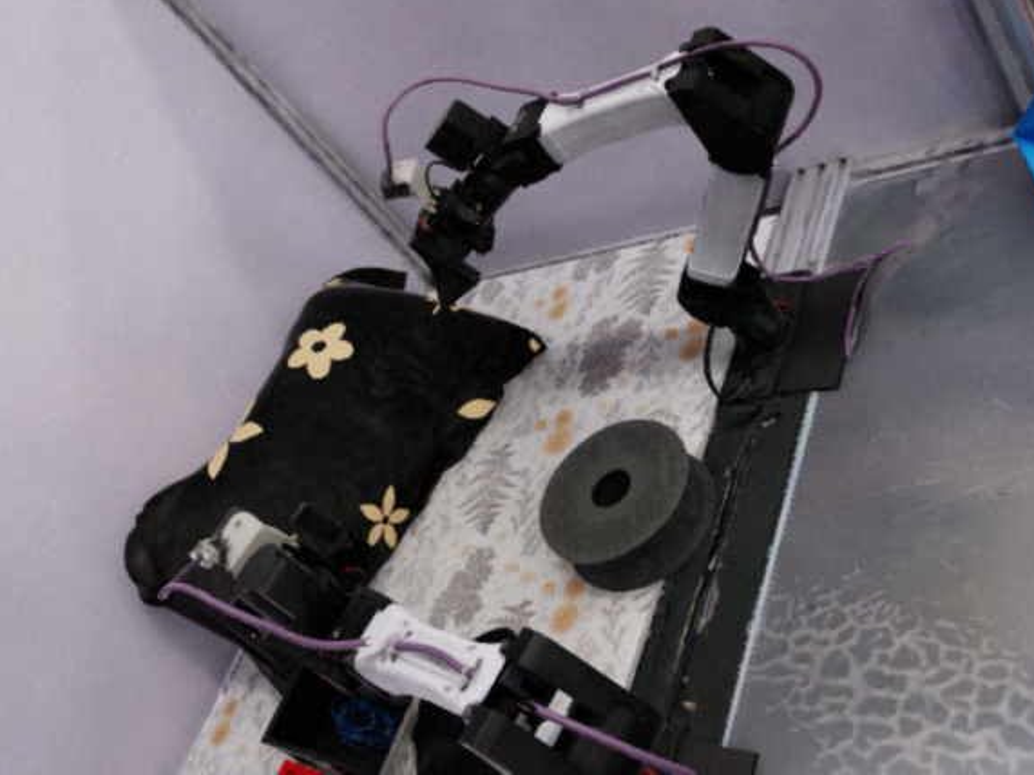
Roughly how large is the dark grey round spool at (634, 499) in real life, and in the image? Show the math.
Actual size ≈ 18.6 cm
Edge pixels: (571, 563), (686, 448)
Apparent size = √((686 − 571)² + (563 − 448)²) = 163 px
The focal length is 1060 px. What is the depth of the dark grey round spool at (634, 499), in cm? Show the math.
Depth = focal length × actual size ÷ apparent size = 1060 × 18.6 ÷ 163 = 121.0 cm
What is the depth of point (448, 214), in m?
1.295
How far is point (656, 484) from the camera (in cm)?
120.1
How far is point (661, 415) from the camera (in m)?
1.368
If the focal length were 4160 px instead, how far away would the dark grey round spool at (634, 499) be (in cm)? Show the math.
Depth = focal length × actual size ÷ apparent size = 4160 × 18.6 ÷ 163 = 474.7 cm
